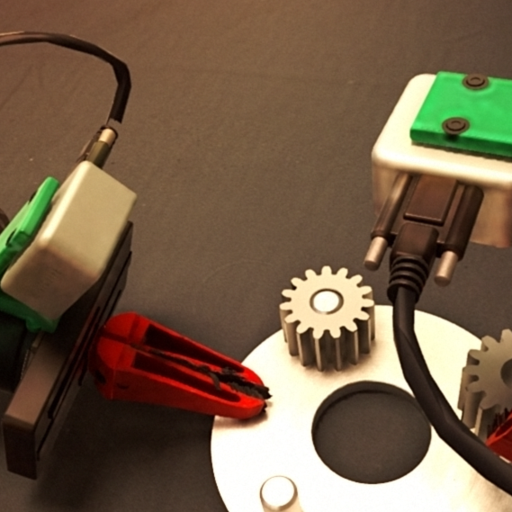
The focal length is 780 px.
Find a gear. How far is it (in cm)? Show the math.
Position in the image: (304, 326)
Endpoints: (325, 266), (329, 363)
Size in the image = sqrt((329 - 325)^2 + (363 - 266)^2) = 97 px
Physical size: about 4.4 cm
Distance = focal length * physical size / size in the image = 780 * 4.4 / 97 = 35.4 cm
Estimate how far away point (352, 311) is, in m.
0.341
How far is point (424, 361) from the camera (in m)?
0.166
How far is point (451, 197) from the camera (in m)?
0.195
